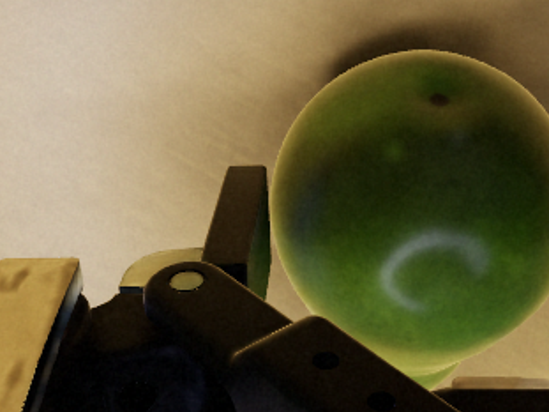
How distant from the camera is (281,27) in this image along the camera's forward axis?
0.668ft

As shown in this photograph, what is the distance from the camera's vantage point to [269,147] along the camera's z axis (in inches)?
8.56

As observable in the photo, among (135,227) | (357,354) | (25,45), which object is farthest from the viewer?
(135,227)

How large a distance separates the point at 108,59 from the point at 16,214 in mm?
52

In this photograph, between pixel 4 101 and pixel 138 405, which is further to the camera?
pixel 4 101

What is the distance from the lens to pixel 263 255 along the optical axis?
0.151 m

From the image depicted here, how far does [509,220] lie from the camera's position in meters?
0.154

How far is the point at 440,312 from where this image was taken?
15.8cm

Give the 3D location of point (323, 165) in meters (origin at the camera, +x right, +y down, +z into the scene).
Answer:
(0.010, -0.008, 0.162)

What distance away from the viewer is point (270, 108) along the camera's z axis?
0.698 ft

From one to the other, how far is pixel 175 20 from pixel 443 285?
0.311ft

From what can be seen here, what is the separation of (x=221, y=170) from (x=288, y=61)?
1.35 inches

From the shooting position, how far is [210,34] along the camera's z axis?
20.6cm

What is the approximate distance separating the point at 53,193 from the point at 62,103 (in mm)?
26

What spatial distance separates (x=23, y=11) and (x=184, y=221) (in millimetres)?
65

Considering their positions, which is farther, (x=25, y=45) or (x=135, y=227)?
(x=135, y=227)

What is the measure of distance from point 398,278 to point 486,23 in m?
0.077

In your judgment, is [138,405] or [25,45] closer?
[138,405]

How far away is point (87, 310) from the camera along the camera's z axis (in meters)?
0.113

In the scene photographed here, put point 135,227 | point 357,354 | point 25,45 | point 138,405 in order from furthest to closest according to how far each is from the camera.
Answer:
point 135,227 > point 25,45 > point 138,405 > point 357,354

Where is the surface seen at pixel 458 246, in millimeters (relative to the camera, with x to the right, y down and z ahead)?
(34, 7, 152)

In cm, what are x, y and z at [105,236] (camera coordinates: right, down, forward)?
(-4.5, 0.8, 23.2)

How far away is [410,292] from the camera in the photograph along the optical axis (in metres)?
0.156
